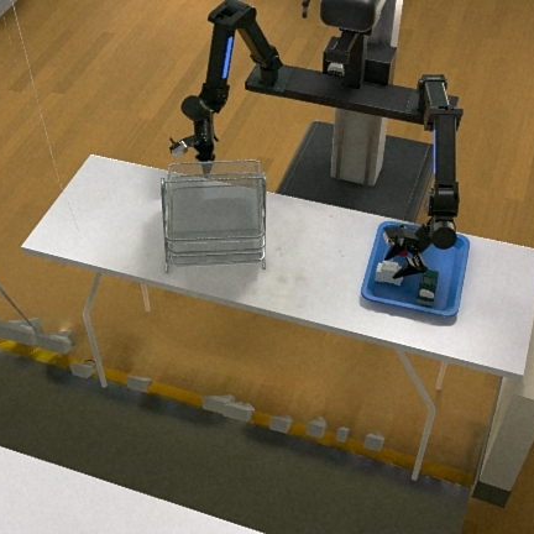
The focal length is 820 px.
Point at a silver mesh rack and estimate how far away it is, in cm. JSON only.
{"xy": [213, 193], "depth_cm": 228.1}
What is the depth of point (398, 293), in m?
2.194
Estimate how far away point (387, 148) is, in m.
3.237
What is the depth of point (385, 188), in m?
3.086
